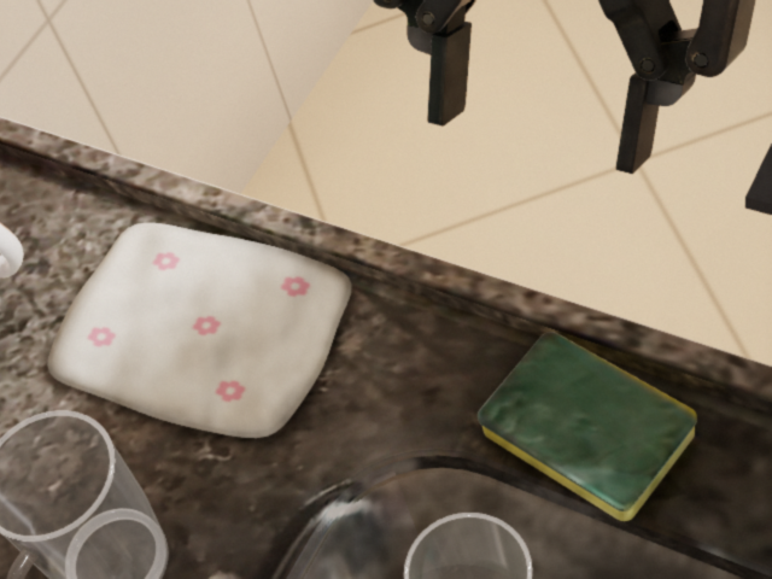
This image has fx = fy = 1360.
| the green sponge - width | 80 millimeters |
| distance camera to the clear glass mug at x=35, y=471 | 824 millimeters |
| the green sponge size along longest axis | 113 millimeters |
| range to the white dish towel | 921 millimeters |
